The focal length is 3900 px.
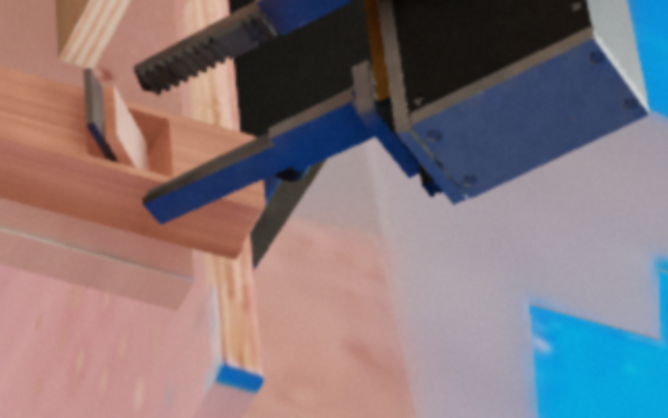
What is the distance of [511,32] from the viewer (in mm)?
1338

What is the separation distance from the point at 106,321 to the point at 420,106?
0.841ft

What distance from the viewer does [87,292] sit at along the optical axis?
158.4cm

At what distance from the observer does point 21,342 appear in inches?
65.06

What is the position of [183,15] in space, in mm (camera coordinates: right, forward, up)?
(-60, 1563, 77)

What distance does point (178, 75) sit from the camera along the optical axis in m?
1.46

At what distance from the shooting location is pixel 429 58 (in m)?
1.35

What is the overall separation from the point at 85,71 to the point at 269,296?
1001 millimetres

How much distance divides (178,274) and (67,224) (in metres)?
0.04

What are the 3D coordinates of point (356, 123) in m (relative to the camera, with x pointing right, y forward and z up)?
(0.008, 1.385, 0.030)

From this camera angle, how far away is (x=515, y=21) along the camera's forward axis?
1.34 m

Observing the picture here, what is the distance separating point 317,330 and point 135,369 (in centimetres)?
92.4

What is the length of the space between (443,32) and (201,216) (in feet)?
0.45

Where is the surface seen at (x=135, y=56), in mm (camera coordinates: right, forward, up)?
(-77, 1519, 59)

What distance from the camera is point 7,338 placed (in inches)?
65.92

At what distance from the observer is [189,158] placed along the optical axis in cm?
144.2

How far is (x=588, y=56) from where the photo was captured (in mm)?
1321
